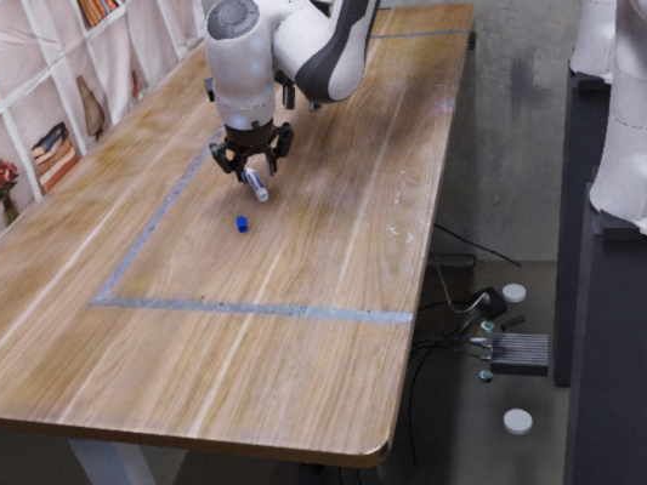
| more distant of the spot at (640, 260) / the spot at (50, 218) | the spot at (50, 218) |
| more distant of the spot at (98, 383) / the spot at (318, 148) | the spot at (318, 148) |
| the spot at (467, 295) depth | 2.22 m |
